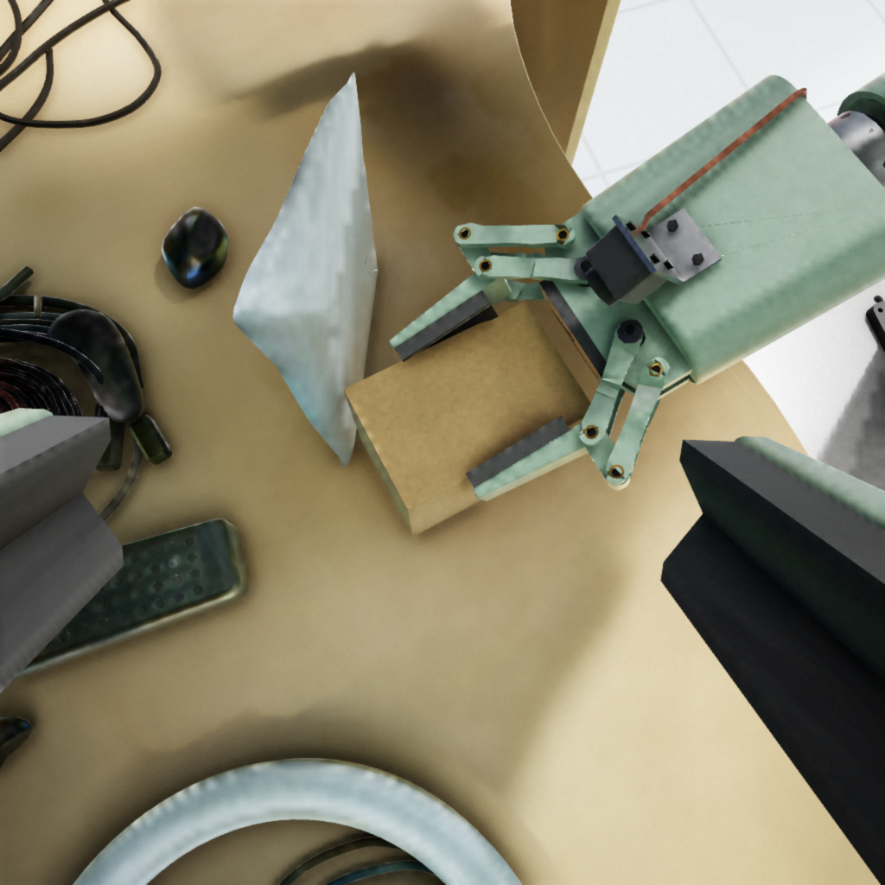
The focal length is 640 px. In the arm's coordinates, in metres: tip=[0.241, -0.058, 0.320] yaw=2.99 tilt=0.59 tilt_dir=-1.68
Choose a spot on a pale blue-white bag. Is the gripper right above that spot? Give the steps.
Pale blue-white bag: at (308, 279)
Spot straight below the gripper: (422, 592)
Gap right in the image: about -0.044 m
Gap up in the image: about 0.103 m
Image right, in the arm's axes = (cos(yaw), sin(yaw)) = (cos(2.99), sin(2.99)) = (-0.989, 0.151)
Image up, in the arm's axes = (-sin(yaw), cos(yaw)) = (-0.151, -0.989)
Move = gap right * image right + gap up * image up = -0.044 * (-0.989, 0.151) + 0.103 * (-0.151, -0.989) = (0.028, -0.109) m
Target = tip + move = (0.241, -0.058) + (0.028, -0.109) = (0.269, -0.167) m
Length of the move = sqrt(0.028^2 + (-0.109)^2) = 0.113 m
Lined up (within 0.02 m)? 0.113 >= 0.02, so no
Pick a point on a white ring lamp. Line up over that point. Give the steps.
White ring lamp: at (345, 784)
Spot straight below the gripper: (422, 592)
Gap right in the image: about -0.034 m
Gap up in the image: about -0.091 m
Image right, in the arm's axes = (cos(yaw), sin(yaw)) = (cos(2.99), sin(2.99)) = (-0.989, 0.151)
Image up, in the arm's axes = (-sin(yaw), cos(yaw)) = (-0.151, -0.989)
Move = gap right * image right + gap up * image up = -0.034 * (-0.989, 0.151) + (-0.091) * (-0.151, -0.989) = (0.047, 0.085) m
Target = tip + move = (0.241, -0.058) + (0.047, 0.085) = (0.288, 0.027) m
Length of the move = sqrt(0.047^2 + 0.085^2) = 0.097 m
Lined up already (within 0.02 m)? 0.097 >= 0.02, so no
